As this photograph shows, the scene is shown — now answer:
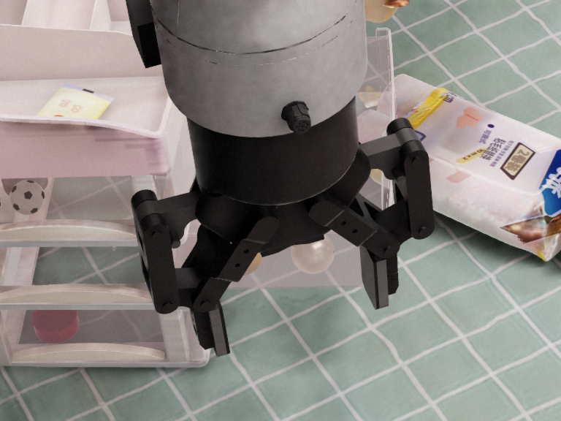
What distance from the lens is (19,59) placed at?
108.3 centimetres

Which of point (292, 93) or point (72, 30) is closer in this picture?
point (292, 93)

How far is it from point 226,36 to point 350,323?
54.7 centimetres

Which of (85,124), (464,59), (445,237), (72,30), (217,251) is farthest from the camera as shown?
(464,59)

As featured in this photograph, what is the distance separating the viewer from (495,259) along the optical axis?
1.20 m

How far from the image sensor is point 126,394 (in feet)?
3.75

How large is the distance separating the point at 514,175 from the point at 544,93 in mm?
156

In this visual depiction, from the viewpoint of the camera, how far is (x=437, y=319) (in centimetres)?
116.6

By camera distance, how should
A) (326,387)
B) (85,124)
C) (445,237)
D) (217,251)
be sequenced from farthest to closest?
(445,237) > (326,387) > (85,124) > (217,251)

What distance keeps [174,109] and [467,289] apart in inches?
11.04

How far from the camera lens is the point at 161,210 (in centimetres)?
74.9

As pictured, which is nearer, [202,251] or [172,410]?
[202,251]

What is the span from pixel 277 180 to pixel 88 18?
462mm

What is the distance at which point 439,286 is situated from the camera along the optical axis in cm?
118.8

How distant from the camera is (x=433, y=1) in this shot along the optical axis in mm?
1418

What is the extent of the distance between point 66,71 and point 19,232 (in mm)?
111

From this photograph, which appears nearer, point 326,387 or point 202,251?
point 202,251

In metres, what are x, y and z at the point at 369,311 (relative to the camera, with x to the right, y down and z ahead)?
(0.064, 0.072, 1.176)

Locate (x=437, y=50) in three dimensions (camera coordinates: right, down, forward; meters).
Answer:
(0.130, -0.132, 1.372)

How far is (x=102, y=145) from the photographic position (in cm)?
100.6

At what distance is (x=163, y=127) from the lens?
100.9 cm

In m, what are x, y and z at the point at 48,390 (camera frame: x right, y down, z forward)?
(-0.161, 0.125, 1.149)

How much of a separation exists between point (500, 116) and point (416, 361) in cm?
21.4
